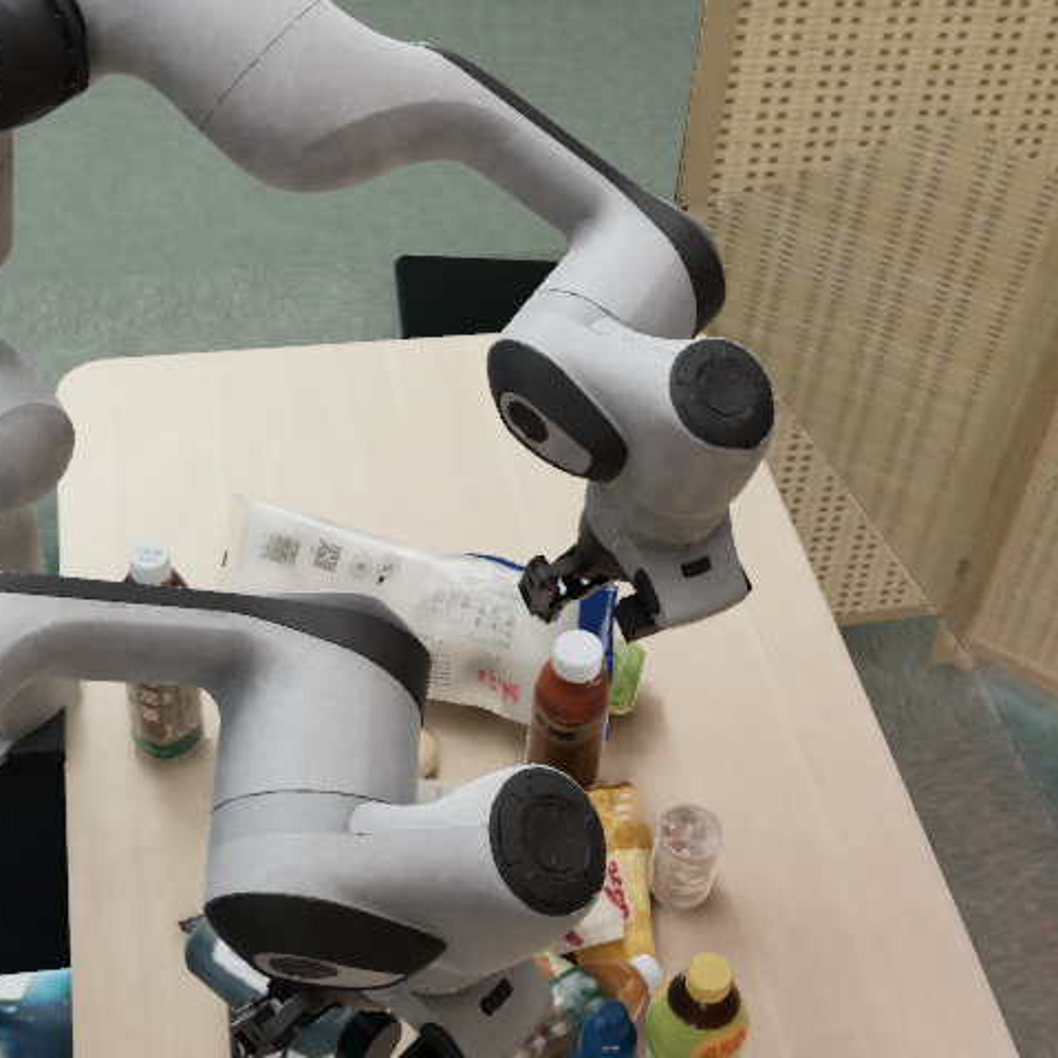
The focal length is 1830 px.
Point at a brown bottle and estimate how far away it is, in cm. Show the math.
Location: (567, 743)
Opposite edges: (529, 716), (605, 729)
Span in pixels = √((605 − 529)² + (729 − 716)²) = 77 px
Physical span ≈ 6.2 cm
Distance = focal length × physical span / span in pixels = 1830 × 6.2 / 77 = 147.4 cm
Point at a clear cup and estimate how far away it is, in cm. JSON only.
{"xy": [671, 873], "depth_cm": 144.3}
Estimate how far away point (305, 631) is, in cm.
85.5
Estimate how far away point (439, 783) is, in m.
1.49
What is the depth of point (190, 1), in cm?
103.7
